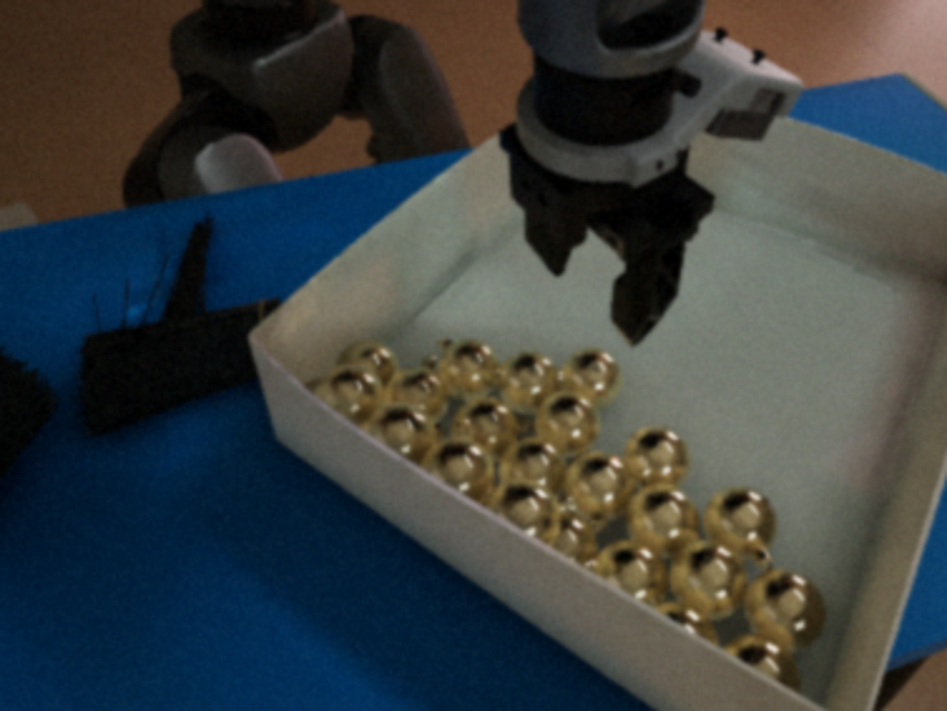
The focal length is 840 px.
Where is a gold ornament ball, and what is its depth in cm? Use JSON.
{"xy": [604, 370], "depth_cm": 40.6}
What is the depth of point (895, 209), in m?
0.489
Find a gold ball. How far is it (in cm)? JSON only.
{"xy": [651, 458], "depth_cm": 37.1}
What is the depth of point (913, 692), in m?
1.044
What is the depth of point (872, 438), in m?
0.414
